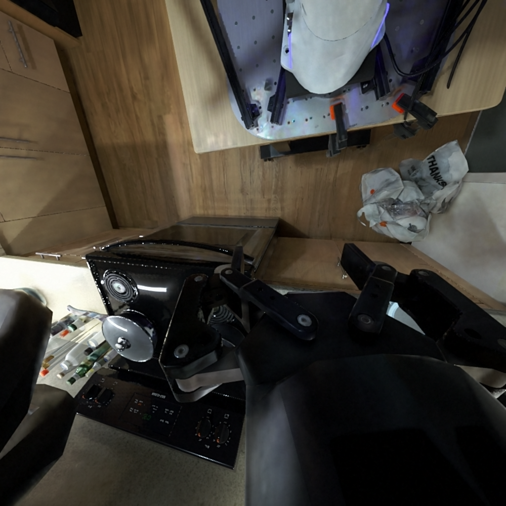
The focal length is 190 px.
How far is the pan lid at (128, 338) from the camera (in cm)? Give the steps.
Actual size ≈ 27.2 cm
Edges: (102, 321), (153, 355)
Apparent size = √((153 - 102)² + (355 - 321)²) = 61 px
Depth = focal length · actual size / apparent size = 190 · 27.2 / 61 = 84.7 cm
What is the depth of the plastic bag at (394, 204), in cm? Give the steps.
Actual size ≈ 30.6 cm
Edges: (386, 236), (402, 180)
Apparent size = √((402 - 386)² + (236 - 180)²) = 58 px
Depth = focal length · actual size / apparent size = 190 · 30.6 / 58 = 100.2 cm
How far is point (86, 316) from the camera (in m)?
1.038
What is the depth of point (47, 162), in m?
1.283
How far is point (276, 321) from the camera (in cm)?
8.4
